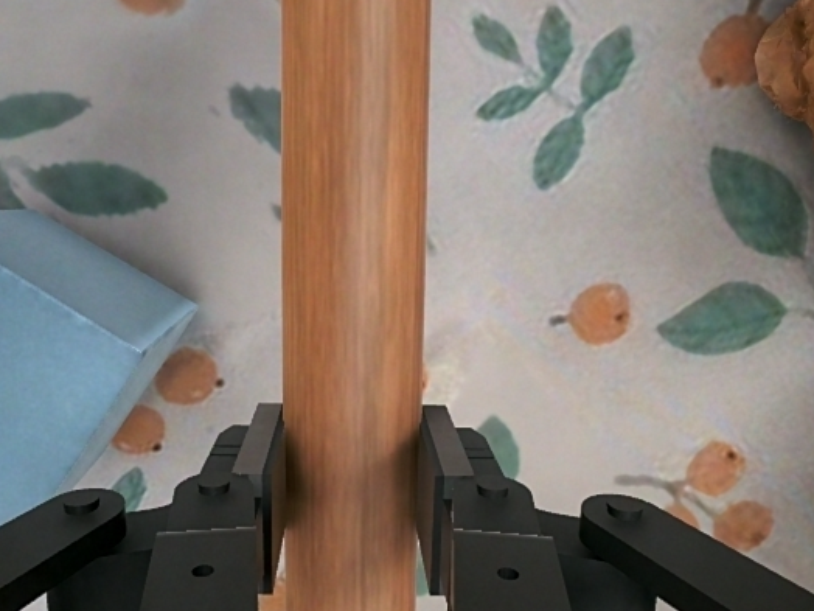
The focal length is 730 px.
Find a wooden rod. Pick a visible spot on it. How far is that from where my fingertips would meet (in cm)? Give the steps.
Where the fingertips would meet: pixel (351, 460), depth ≈ 15.0 cm
Wooden rod: pixel (348, 579), depth ≈ 13.9 cm
Ahead = object depth − fingertip depth = 13.9 − 15.0 = -1.1 cm
Right of the fingertips ≈ -0.1 cm
Down from the fingertips ≈ 2.0 cm
Total distance = √(ahead² + right² + down²) = √((-1.1)² + (-0.1)² + 2.0²) = 2.3 cm
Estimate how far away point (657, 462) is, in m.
0.278
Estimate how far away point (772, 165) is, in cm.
25.4
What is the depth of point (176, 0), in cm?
24.0
